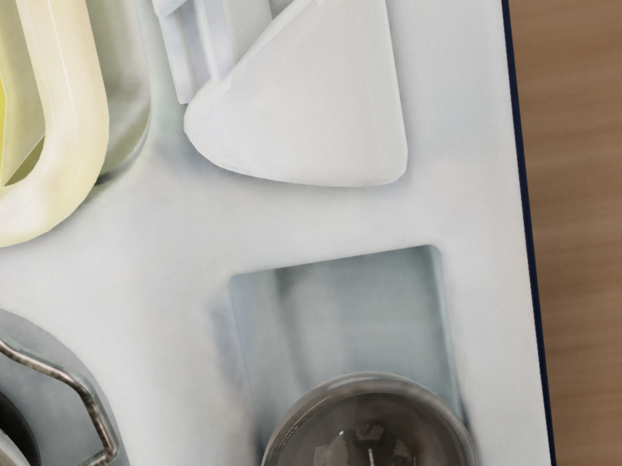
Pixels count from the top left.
Compare the spot at (268, 221) with the spot at (9, 344): which one is closer to the camera?
The spot at (268, 221)
I'd like the distance from the camera to the spot at (6, 62).
5 in
Work out whether the spot at (190, 13) or the spot at (172, 359) is the more distant one.
The spot at (172, 359)
Depth estimate for the spot at (433, 87), please.
5 in
Roughly how far is the spot at (193, 82) from the spot at (9, 344) in the actual scene?
3 in
From the viewpoint of this shot, is the spot at (193, 82) under 10 in away?
Yes
Judging from the image, how far is the spot at (6, 62) from the spot at (172, 359)?
2 in
